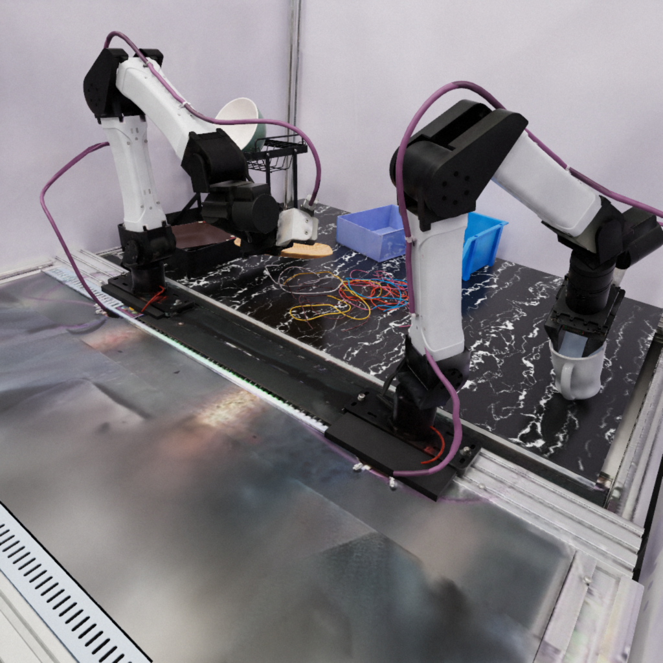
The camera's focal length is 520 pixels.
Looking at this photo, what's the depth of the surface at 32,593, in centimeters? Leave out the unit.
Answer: 51.6
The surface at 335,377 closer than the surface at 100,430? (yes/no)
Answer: No.
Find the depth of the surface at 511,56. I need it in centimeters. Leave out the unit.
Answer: 122.6
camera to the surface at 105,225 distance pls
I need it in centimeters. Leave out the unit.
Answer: 127.4
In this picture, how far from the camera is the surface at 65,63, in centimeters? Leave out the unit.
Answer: 106.9
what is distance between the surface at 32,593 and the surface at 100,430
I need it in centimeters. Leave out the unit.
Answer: 23.8
